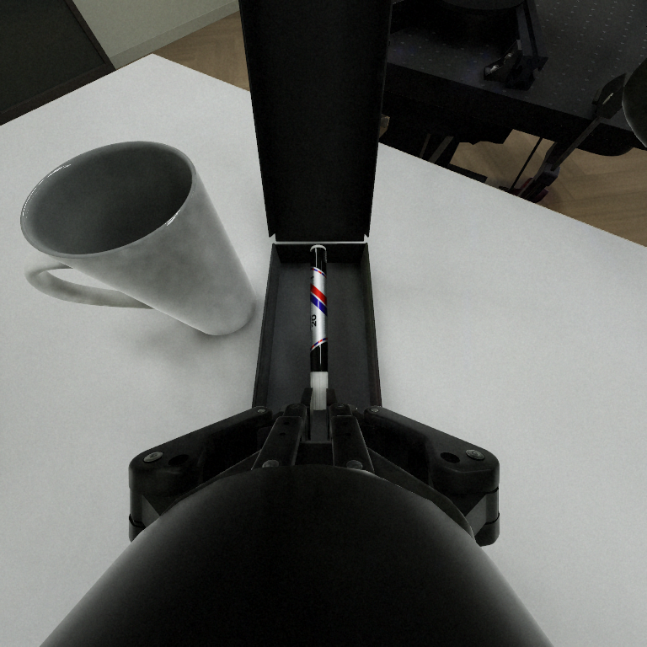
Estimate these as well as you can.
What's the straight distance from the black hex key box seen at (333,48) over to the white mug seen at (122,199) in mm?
176 millimetres
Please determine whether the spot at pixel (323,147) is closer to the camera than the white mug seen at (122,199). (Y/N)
N
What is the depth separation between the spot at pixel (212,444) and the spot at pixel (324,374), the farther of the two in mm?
77 millimetres
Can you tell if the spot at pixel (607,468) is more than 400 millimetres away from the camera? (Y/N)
N
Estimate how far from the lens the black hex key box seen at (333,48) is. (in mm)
145 millimetres
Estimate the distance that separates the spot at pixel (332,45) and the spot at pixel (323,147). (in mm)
54 millimetres
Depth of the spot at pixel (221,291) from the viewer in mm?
157 millimetres
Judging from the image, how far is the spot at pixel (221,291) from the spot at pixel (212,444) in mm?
105 millimetres
